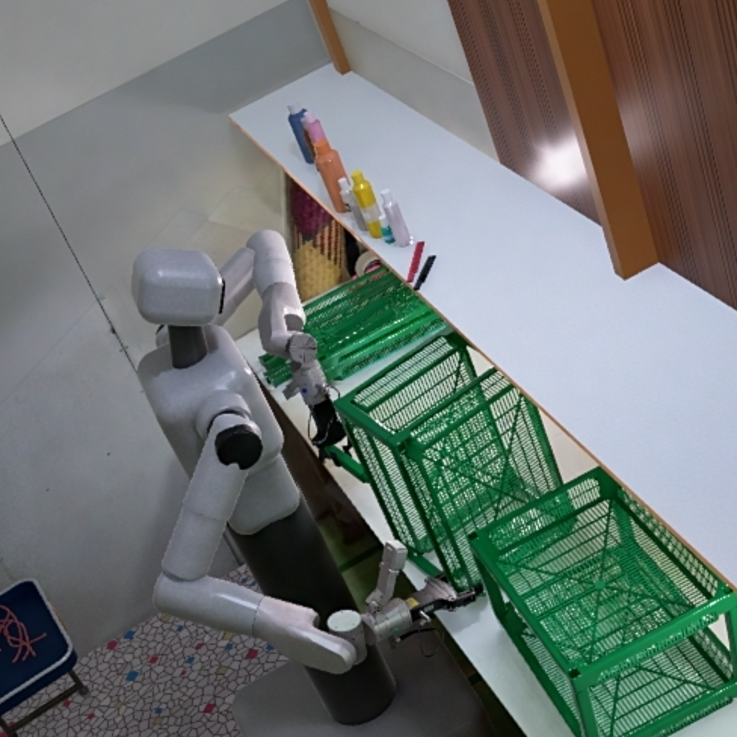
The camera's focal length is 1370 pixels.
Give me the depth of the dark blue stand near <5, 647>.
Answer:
about 11.3 ft
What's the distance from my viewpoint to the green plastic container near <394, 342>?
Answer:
about 10.7 ft
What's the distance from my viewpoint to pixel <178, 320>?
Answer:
about 8.2 ft
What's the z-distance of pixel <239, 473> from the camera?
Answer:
about 7.9 ft
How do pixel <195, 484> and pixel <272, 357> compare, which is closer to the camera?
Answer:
pixel <195, 484>
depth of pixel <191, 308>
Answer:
about 8.2 ft
